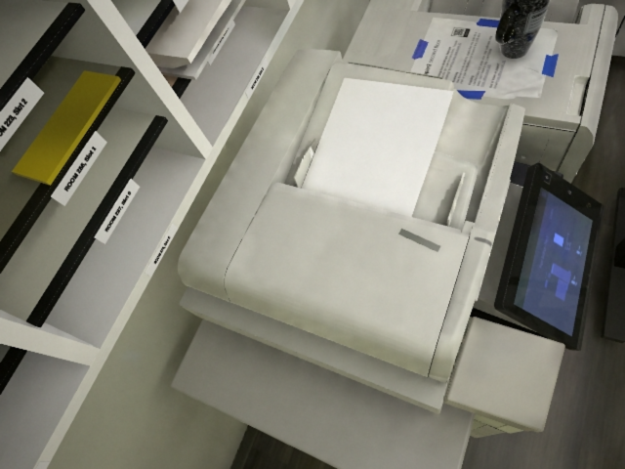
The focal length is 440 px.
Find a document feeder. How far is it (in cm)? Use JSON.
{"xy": [352, 274], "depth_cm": 66.8}
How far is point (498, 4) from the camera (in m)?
1.13
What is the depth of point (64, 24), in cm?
32.2
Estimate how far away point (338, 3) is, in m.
1.42
